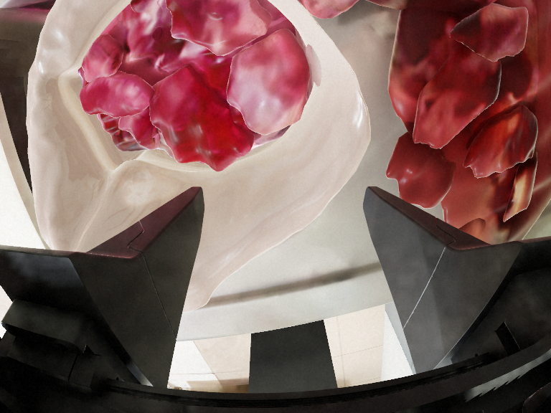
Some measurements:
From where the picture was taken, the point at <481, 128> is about 16.9 centimeters away.
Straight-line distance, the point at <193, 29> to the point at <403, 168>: 18.4 centimeters.
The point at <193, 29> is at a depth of 18.5 centimeters.
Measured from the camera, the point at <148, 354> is 6.1 centimeters away.
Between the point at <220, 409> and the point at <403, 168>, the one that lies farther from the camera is the point at <403, 168>.
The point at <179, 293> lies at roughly 8.3 centimeters from the camera.
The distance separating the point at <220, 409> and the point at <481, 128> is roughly 23.0 centimeters.
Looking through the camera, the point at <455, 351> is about 6.1 centimeters away.
